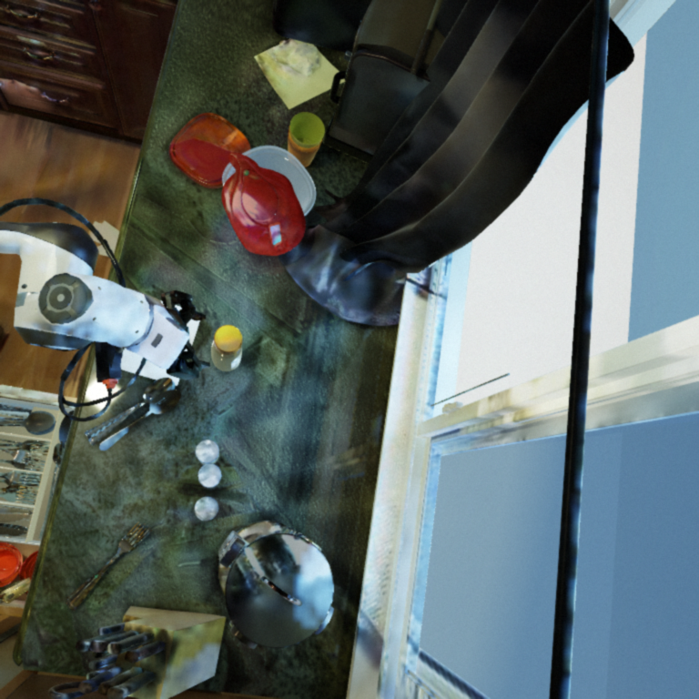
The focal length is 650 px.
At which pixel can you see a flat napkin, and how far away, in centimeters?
(292, 82), 154.4 centimeters

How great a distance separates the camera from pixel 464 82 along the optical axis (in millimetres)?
1037

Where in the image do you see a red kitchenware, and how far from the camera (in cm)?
(268, 227), 136.2 cm

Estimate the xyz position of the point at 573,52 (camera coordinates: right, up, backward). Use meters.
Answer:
(0.233, 0.309, -0.672)

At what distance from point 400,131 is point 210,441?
2.415ft

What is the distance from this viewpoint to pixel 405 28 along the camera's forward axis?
1.201 meters

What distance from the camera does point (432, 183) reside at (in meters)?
1.141

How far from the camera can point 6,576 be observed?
4.259 feet

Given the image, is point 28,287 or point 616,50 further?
point 28,287

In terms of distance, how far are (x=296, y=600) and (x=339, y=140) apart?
1.007 m

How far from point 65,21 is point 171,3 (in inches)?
15.05

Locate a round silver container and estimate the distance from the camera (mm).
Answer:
(260, 604), 959 mm

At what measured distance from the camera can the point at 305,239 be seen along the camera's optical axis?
145.0 cm

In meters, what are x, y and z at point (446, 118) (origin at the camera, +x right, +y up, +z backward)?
(0.169, 0.401, -1.124)

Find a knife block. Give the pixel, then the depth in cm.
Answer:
[146, 636], 101.2 cm

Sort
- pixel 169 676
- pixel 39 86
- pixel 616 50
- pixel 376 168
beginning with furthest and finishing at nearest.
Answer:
pixel 39 86
pixel 376 168
pixel 169 676
pixel 616 50

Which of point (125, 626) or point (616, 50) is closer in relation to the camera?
point (616, 50)

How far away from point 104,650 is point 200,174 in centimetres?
96.5

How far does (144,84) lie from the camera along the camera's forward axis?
1.968m

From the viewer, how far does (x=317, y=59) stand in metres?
1.550

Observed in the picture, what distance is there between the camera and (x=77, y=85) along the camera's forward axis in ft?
6.734
